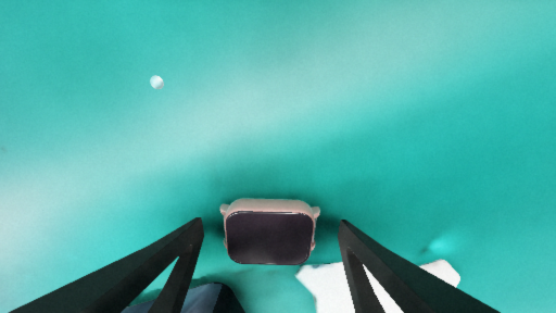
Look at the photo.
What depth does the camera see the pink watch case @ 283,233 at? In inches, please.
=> It's about 4 inches away.
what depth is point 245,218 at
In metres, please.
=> Somewhere near 0.10 metres.
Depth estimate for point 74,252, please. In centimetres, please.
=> Point 74,252 sits about 13 centimetres away.
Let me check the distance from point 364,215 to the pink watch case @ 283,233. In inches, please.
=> Roughly 2 inches.
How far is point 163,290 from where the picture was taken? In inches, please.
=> The camera is 3 inches from point 163,290.
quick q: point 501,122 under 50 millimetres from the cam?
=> No
